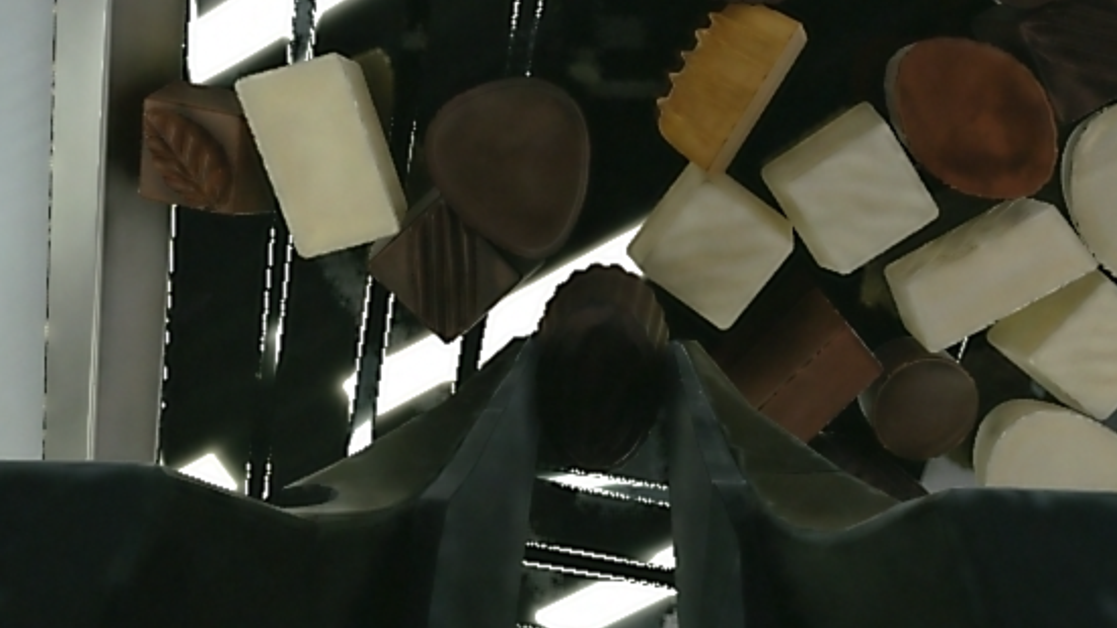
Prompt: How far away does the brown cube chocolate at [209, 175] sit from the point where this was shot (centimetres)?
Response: 15.6

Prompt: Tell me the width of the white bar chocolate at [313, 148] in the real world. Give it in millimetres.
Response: 23

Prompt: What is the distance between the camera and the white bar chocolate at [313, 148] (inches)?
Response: 6.3

